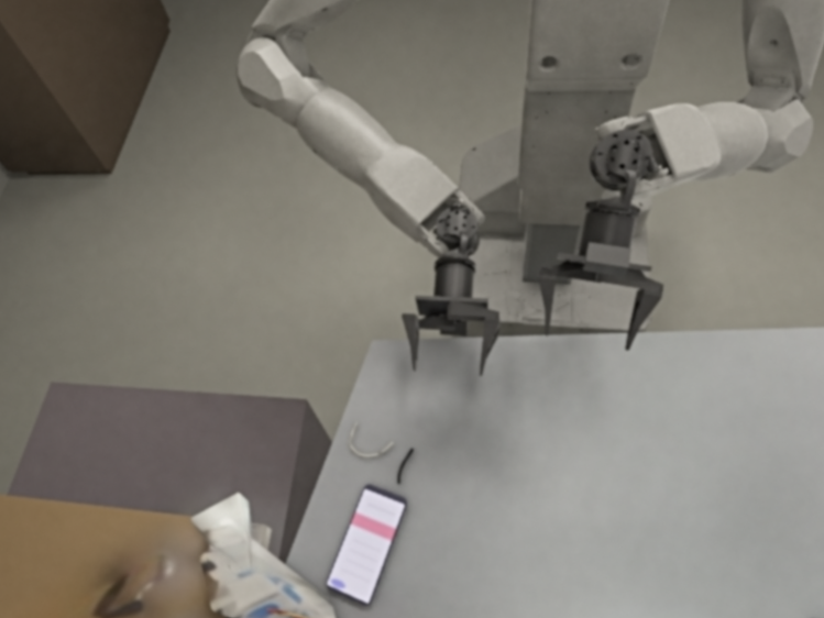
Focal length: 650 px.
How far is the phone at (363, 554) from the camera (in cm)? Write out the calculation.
Real span ≈ 15.8 cm
Endpoints: (347, 597), (388, 490)
Span in pixels = √((388 − 347)² + (597 − 490)²) = 115 px
Distance = focal length × real span / span in pixels = 650 × 15.8 / 115 = 89.3 cm
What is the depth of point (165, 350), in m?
2.081
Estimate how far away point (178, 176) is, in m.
2.477
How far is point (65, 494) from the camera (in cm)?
134.4
